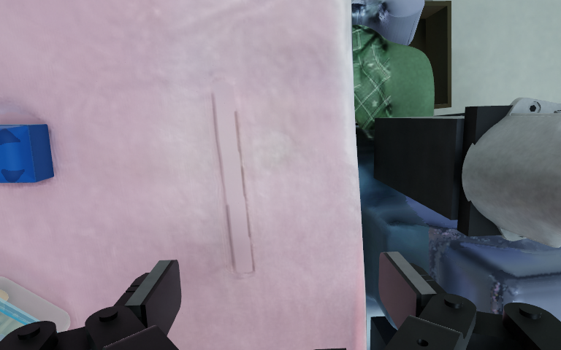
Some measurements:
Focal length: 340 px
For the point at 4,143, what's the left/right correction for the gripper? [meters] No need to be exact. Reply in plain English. The lateral offset of the point at 4,143 from the gripper fingertips is 0.29 m left.
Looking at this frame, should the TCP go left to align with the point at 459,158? No
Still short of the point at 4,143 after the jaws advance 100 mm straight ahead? Yes
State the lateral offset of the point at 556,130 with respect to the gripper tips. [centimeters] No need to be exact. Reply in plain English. The lateral move that lines the hand up with the point at 556,130 is 29 cm right.
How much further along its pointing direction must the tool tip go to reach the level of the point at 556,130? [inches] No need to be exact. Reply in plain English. To be level with the point at 556,130, the gripper must still advance 8 in.
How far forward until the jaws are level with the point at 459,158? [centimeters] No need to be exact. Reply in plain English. The fingertips would come level with the point at 459,158 after a forward move of 31 cm.
